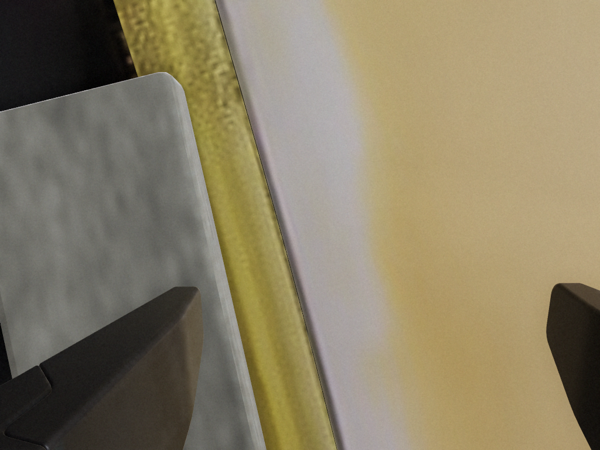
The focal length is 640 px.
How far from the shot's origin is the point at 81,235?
0.15m

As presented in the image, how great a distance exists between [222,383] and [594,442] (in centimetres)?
7.9

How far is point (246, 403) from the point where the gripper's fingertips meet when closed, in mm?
51

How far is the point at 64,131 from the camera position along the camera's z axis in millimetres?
147

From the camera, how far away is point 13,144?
147 millimetres

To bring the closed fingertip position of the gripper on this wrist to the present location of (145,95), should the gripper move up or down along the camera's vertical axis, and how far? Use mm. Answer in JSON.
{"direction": "up", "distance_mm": 44}

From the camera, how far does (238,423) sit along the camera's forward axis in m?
0.14

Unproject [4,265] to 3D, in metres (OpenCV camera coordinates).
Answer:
(-0.067, 0.009, 0.147)

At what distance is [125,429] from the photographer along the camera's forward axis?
2.85 inches

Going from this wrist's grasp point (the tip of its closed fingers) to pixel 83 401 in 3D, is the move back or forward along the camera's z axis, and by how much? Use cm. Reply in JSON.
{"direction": "back", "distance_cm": 4.4}

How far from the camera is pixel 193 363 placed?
0.325 feet

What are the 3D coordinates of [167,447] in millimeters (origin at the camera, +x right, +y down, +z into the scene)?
(-18, 30, 87)

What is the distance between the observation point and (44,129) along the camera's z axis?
14.7cm

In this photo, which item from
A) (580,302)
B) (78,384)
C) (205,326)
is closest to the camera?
(78,384)

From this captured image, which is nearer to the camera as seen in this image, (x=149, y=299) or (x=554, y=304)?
(x=554, y=304)

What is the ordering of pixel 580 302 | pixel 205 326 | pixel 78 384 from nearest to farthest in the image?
pixel 78 384 → pixel 580 302 → pixel 205 326

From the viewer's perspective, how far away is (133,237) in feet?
0.48

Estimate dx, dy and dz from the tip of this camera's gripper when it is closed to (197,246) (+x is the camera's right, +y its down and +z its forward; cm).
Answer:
(-3.5, -1.0, 3.7)

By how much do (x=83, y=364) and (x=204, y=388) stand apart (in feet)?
0.24

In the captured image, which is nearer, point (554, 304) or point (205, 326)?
point (554, 304)

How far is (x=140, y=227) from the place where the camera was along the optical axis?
145 mm

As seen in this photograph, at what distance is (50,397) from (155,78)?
9.6cm

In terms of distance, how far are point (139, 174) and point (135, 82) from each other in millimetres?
21

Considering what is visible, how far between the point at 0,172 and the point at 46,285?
28 mm

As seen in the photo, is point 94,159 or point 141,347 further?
point 94,159

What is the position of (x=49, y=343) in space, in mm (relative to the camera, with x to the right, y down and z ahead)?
(-57, 27, 146)
